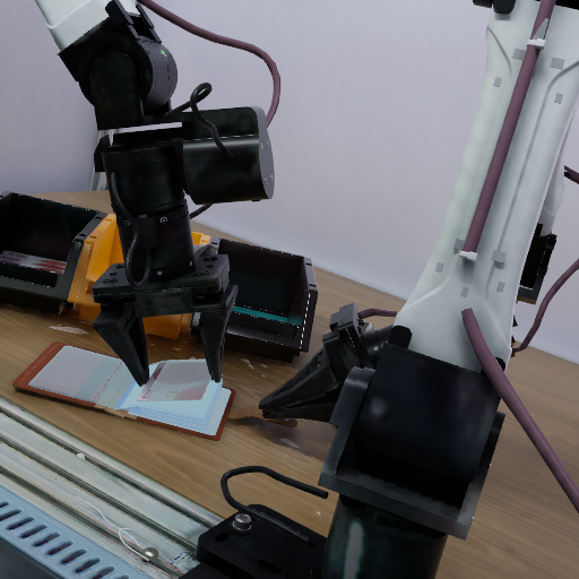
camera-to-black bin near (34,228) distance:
1.00 m.
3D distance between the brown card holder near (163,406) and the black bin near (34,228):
0.40 m.
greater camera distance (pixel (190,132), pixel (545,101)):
Pixel (190,132).
